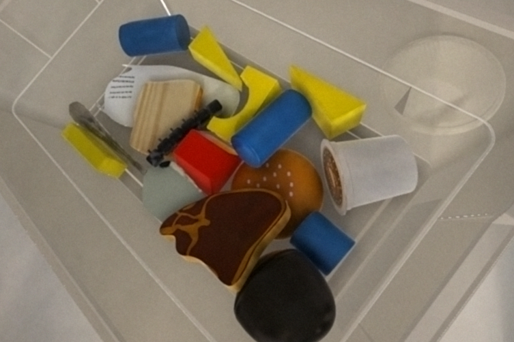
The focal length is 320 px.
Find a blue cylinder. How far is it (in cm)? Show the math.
Pixel: (162, 37)
Edge pixels: (119, 42), (189, 31)
Span in pixels = √((189 - 119)² + (42 - 31)²) = 71 px
True span ≈ 6.6 cm
Distance from the camera = focal length · true span / span in pixels = 320 · 6.6 / 71 = 29.7 cm
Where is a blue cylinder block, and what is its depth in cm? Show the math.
Pixel: (258, 145)
Edge pixels: (239, 157), (304, 96)
Span in pixels = √((304 - 239)² + (157 - 96)²) = 89 px
True span ≈ 6.3 cm
Distance from the camera = focal length · true span / span in pixels = 320 · 6.3 / 89 = 22.7 cm
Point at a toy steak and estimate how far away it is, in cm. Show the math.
Pixel: (239, 239)
Edge pixels: (197, 262), (248, 188)
Span in pixels = √((248 - 197)² + (262 - 188)²) = 90 px
True span ≈ 5.9 cm
Distance from the camera = focal length · true span / span in pixels = 320 · 5.9 / 90 = 21.0 cm
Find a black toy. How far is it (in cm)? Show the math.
Pixel: (283, 286)
Edge pixels: (249, 336), (319, 271)
Span in pixels = √((319 - 249)² + (336 - 271)²) = 96 px
True span ≈ 5.2 cm
Distance from the camera = focal length · true span / span in pixels = 320 · 5.2 / 96 = 17.3 cm
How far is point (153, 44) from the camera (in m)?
0.29
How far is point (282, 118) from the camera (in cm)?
22.0
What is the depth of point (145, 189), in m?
0.26
